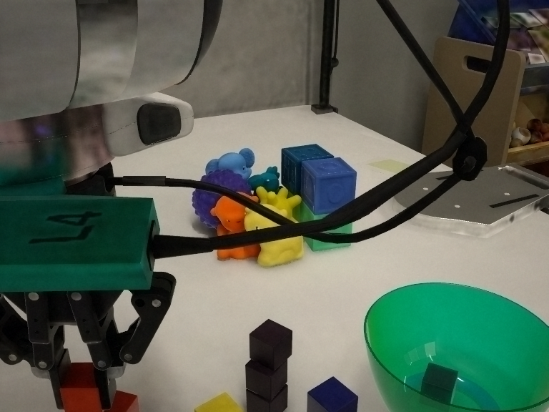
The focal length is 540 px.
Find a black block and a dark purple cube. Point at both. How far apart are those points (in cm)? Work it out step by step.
Black block: at (279, 402), depth ≈ 44.7 cm
Dark purple cube: at (279, 337), depth ≈ 42.8 cm
Offset across the image ≈ 5.9 cm
Depth offset = 44.7 − 42.8 = 1.9 cm
Total distance = √(offset across the image² + depth offset²) = √(5.9² + 1.9²) = 6.2 cm
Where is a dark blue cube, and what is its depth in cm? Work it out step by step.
Position in the image: (289, 169)
Opposite edges: (281, 183), (315, 143)
Span in the image = √((315 − 281)² + (183 − 143)²) = 52 px
Physical span ≈ 7.4 cm
Depth = focal length × physical span / span in the image = 540 × 7.4 / 52 = 76.8 cm
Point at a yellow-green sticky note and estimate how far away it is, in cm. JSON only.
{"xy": [384, 167], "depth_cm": 96.7}
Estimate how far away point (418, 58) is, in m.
0.206
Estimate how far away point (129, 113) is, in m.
0.292
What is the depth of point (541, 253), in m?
0.696
